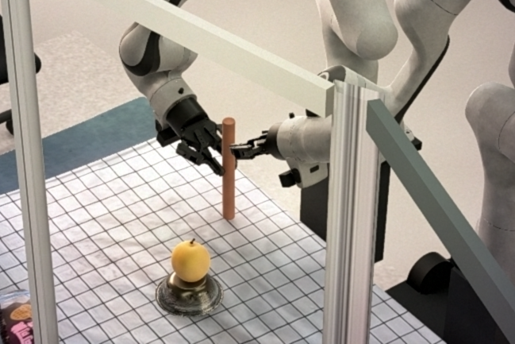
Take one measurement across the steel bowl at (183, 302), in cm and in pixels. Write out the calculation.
True span ≈ 13.4 cm
Edges: (154, 293), (223, 296)
Apparent span = √((223 − 154)² + (296 − 293)²) = 69 px
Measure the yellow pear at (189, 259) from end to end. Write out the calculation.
True span ≈ 7.7 cm
Edges: (176, 246), (204, 275)
Apparent span = √((204 − 176)² + (275 − 246)²) = 40 px
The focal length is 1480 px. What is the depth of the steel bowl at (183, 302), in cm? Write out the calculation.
Distance from the camera = focal length × true span / apparent span = 1480 × 13.4 / 69 = 287.4 cm
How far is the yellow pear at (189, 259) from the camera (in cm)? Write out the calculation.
Distance from the camera = focal length × true span / apparent span = 1480 × 7.7 / 40 = 284.9 cm
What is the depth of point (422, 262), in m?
3.665
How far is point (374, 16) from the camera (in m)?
2.981
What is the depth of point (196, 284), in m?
2.848
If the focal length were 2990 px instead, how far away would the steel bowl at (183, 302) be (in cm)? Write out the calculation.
Distance from the camera = focal length × true span / apparent span = 2990 × 13.4 / 69 = 580.7 cm
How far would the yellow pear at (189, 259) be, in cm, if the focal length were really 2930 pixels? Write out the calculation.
Distance from the camera = focal length × true span / apparent span = 2930 × 7.7 / 40 = 564.0 cm
